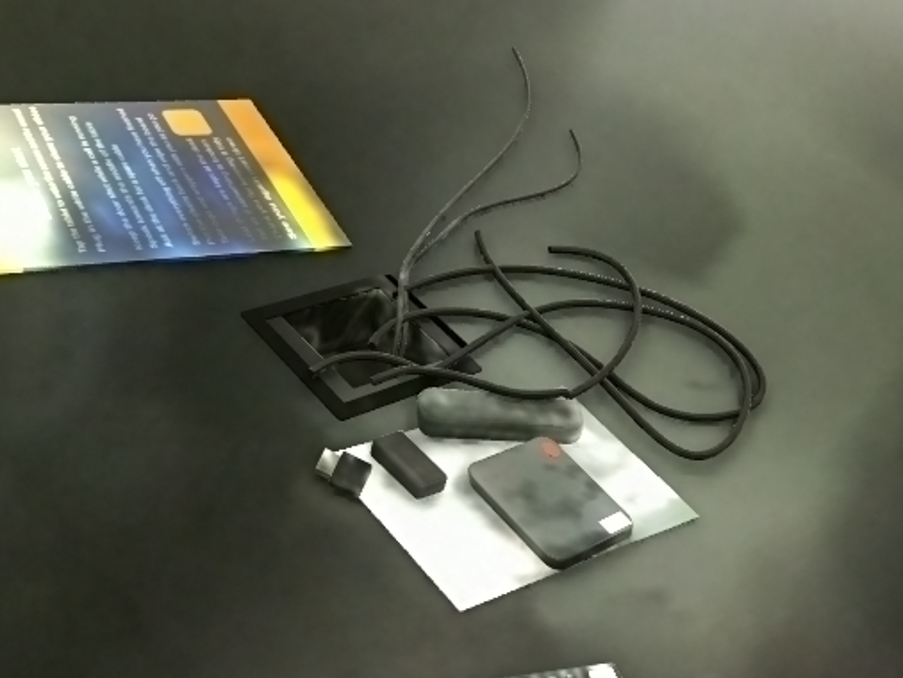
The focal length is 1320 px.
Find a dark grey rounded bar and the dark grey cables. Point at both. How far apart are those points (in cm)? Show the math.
Dark grey rounded bar: at (538, 416), depth: about 84.3 cm
Dark grey cables: at (636, 291), depth: about 99.9 cm
Gap across the image: about 12.5 cm
Depth gap = 99.9 - 84.3 = 15.6 cm
Straight-line distance = sqrt(gap across the image^2 + depth gap^2) = sqrt(12.5^2 + 15.6^2) = 20.0 cm
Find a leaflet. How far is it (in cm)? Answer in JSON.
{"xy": [127, 175], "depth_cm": 96.2}
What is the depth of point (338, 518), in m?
0.751
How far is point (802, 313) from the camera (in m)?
1.065
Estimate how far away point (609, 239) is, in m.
1.078
